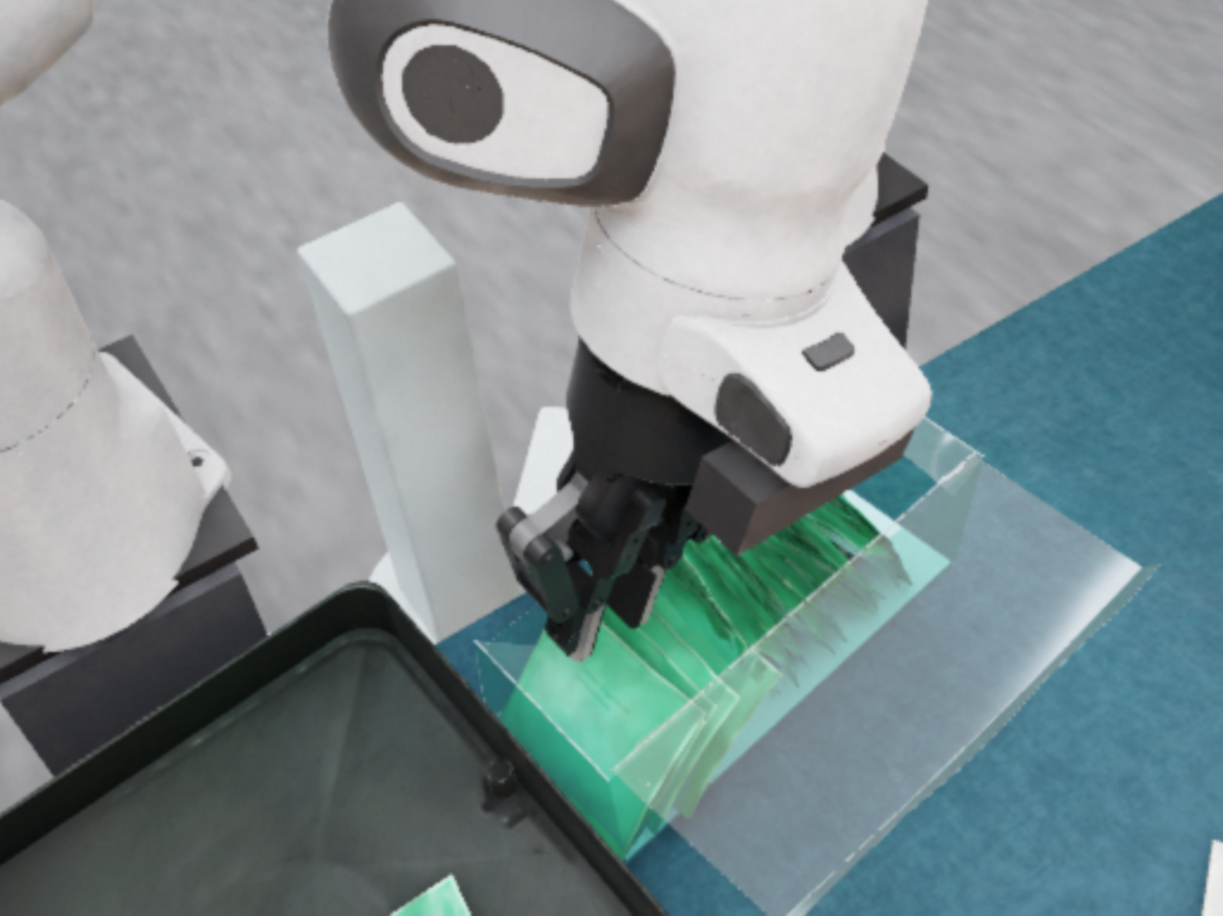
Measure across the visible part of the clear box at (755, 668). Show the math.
Physical span ≈ 25.2 cm
Edge pixels: (595, 818), (982, 457)
Span in the image = √((982 - 595)² + (818 - 457)²) = 529 px
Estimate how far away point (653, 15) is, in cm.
41.4
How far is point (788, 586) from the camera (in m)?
0.698
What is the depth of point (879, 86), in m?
0.424
